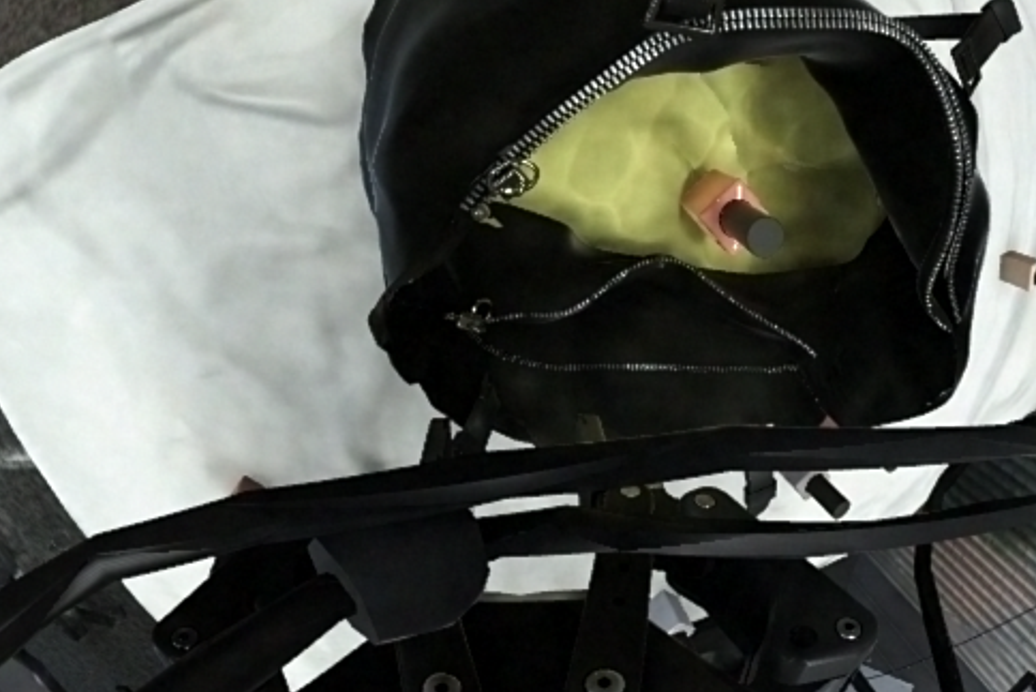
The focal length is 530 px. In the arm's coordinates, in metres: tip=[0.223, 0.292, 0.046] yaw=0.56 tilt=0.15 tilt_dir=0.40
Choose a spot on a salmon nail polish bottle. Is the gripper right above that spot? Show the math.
Salmon nail polish bottle: pixel (711, 196)
Going straight down, the gripper lands at: (485, 346)
Error right in the picture ≈ 0.103 m
Error up in the picture ≈ 0.071 m
Picture right, in the arm's axes = (cos(yaw), sin(yaw)) = (cos(0.56), sin(0.56)) = (0.847, 0.531)
Picture up, in the arm's axes = (-sin(yaw), cos(yaw)) = (-0.531, 0.847)
Move = error right * picture right + error up * picture up = 0.103 * (0.847, 0.531) + 0.071 * (-0.531, 0.847) = (0.050, 0.115) m
Goal = tip + move = (0.223, 0.292) + (0.050, 0.115) = (0.273, 0.407) m
Distance to move = sqrt(0.050^2 + 0.115^2) = 0.125 m
Lined up (within 0.02 m)? 0.125 >= 0.02, so no
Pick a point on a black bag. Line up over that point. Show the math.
Black bag: pixel (444, 86)
Going straight down, the gripper lands at: (485, 346)
Error right in the picture ≈ -0.018 m
Error up in the picture ≈ 0.110 m
Picture right, in the arm's axes = (cos(yaw), sin(yaw)) = (cos(0.56), sin(0.56)) = (0.847, 0.531)
Picture up, in the arm's axes = (-sin(yaw), cos(yaw)) = (-0.531, 0.847)
Move = error right * picture right + error up * picture up = -0.018 * (0.847, 0.531) + 0.110 * (-0.531, 0.847) = (-0.074, 0.084) m
Goal = tip + move = (0.223, 0.292) + (-0.074, 0.084) = (0.149, 0.376) m
Distance to move = sqrt((-0.074)^2 + 0.084^2) = 0.112 m
Lined up before the move (within 0.02 m)? 0.112 >= 0.02, so no
